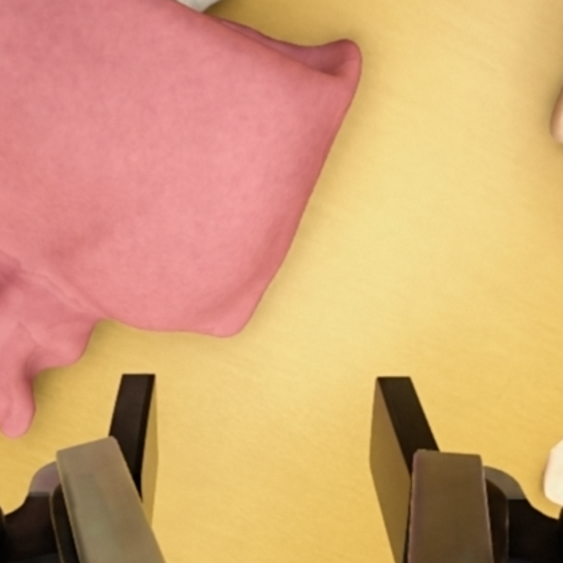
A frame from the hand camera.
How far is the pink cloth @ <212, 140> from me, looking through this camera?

Looks like 11 in.

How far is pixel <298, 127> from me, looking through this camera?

Looks like 12 in.

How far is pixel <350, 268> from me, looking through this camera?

Looks like 15 in.

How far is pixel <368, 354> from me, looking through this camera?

Looks like 15 in.

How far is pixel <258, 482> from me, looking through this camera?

Looks like 16 in.

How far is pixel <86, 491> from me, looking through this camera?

Looks like 5 in.

